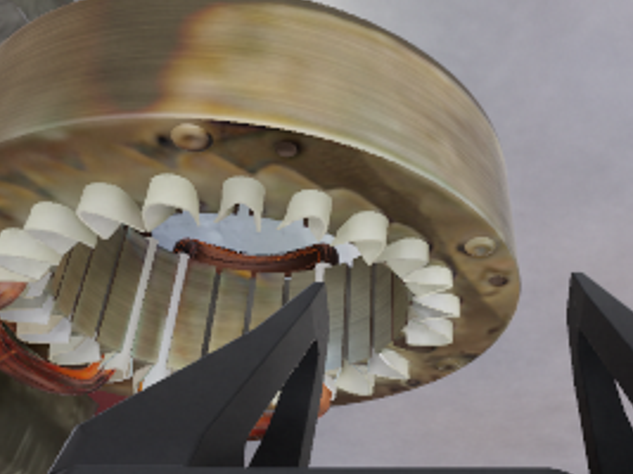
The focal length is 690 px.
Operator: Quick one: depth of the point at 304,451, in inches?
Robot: 6.0
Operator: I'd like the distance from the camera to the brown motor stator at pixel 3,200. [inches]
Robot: 5.9
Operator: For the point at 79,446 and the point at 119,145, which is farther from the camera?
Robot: point at 119,145
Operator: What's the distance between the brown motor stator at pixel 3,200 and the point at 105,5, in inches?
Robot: 1.7
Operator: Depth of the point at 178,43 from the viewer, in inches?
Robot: 5.4
